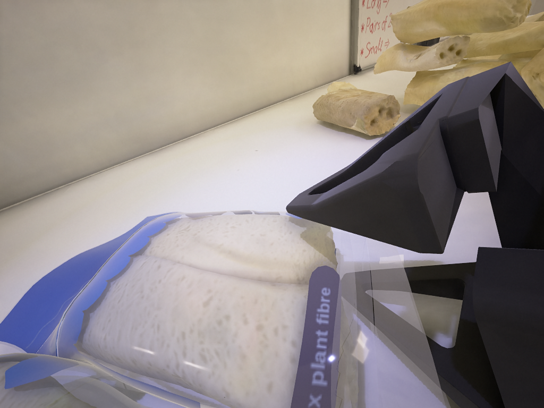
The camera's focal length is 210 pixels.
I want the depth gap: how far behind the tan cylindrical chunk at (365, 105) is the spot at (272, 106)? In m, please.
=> 0.311
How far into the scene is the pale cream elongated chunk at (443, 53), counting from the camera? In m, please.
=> 0.301
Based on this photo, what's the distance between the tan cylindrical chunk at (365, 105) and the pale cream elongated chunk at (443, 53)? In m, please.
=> 0.123
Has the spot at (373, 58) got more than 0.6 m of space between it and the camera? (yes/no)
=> yes
